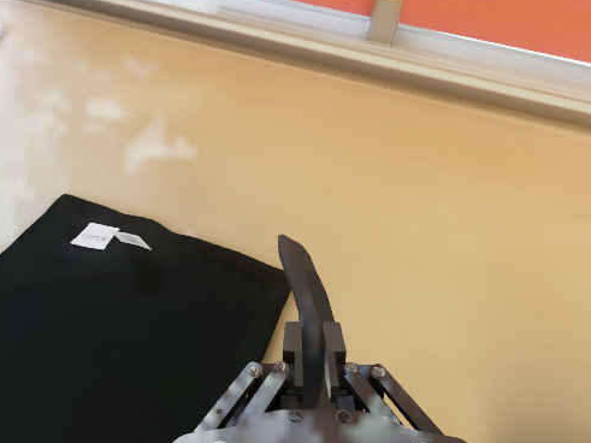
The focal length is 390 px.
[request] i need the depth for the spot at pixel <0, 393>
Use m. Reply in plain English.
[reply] The spot at pixel <0, 393> sits 0.343 metres from the camera.
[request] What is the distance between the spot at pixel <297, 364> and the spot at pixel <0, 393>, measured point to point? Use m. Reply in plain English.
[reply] From the spot at pixel <297, 364> to the spot at pixel <0, 393> it is 0.343 metres.
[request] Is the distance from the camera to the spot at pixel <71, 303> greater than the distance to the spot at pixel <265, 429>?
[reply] yes
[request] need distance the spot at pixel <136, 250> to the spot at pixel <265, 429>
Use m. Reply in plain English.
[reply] In the real scene, the spot at pixel <136, 250> and the spot at pixel <265, 429> are separated by 0.358 metres, point to point.
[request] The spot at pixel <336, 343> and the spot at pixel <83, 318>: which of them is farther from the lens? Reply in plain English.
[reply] Of the spot at pixel <336, 343> and the spot at pixel <83, 318>, the one farther from the camera is the spot at pixel <83, 318>.
